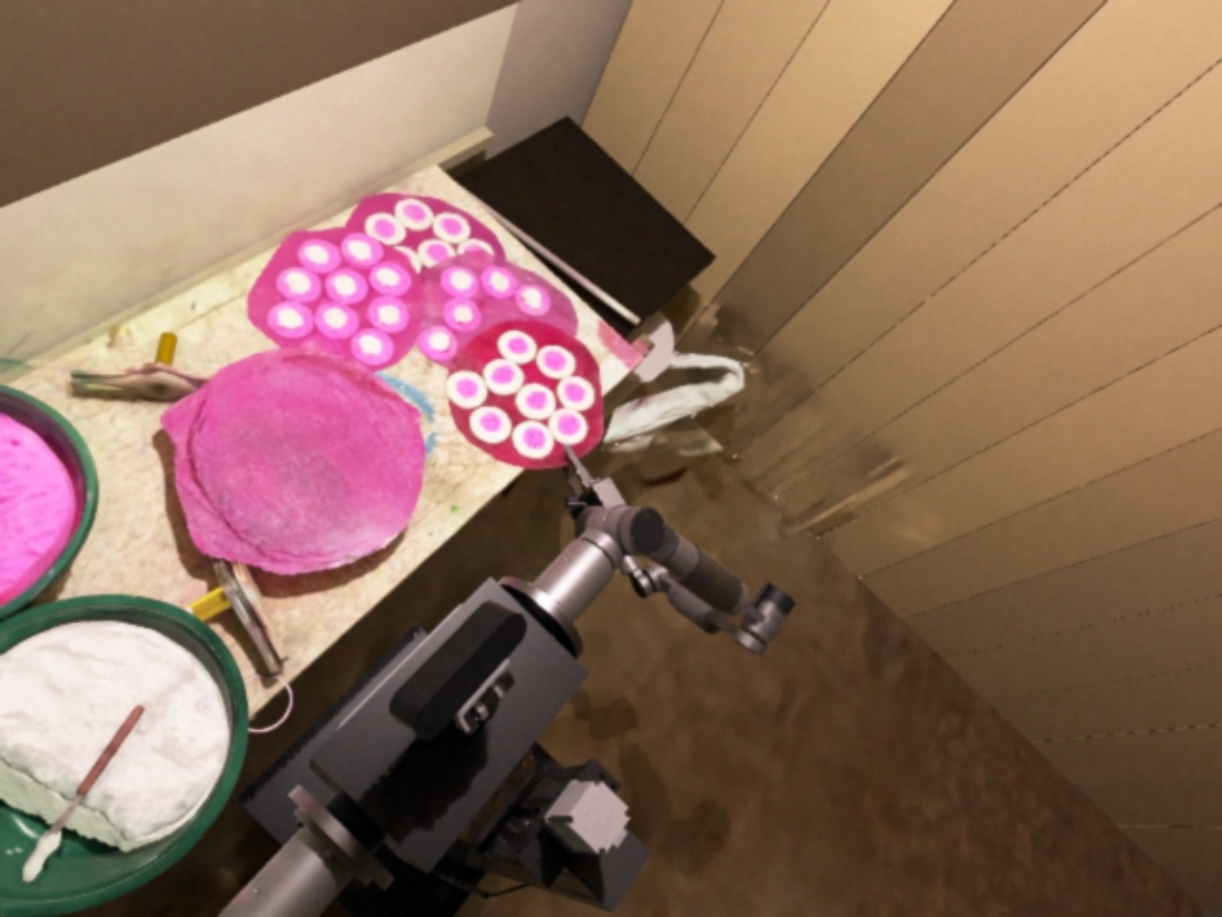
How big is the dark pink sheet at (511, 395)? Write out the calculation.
Actual size: about 33.7 cm
Edge pixels: (449, 401), (601, 388)
Size in the image = sqrt((601 - 449)^2 + (401 - 388)^2) = 153 px
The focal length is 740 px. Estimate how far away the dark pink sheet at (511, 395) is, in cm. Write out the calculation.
Depth = focal length * actual size / size in the image = 740 * 33.7 / 153 = 163.0 cm
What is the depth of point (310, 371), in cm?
132.0
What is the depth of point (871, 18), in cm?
157.8
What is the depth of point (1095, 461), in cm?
188.4
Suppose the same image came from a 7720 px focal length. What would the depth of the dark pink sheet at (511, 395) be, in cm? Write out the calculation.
Depth = focal length * actual size / size in the image = 7720 * 33.7 / 153 = 1700.4 cm
